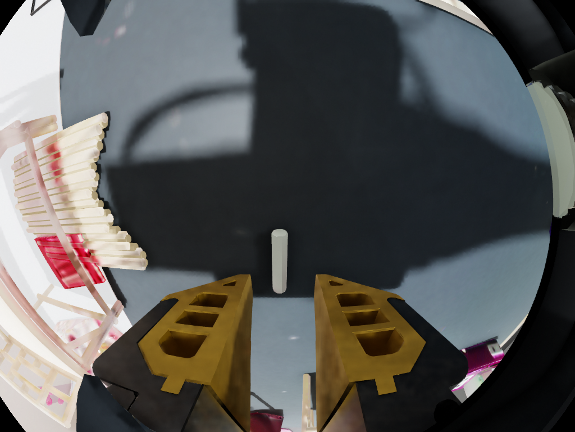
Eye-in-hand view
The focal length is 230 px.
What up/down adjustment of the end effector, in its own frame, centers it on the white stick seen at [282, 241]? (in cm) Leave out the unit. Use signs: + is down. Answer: -1.5
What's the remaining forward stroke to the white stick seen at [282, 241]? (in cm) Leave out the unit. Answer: 0.9
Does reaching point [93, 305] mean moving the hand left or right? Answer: left
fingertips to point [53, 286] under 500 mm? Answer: yes
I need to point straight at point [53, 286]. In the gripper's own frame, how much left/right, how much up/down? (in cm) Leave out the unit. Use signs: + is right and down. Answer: (-22.0, 5.2)
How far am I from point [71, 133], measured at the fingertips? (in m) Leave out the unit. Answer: 0.124
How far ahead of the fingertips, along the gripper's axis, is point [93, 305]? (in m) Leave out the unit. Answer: 0.017
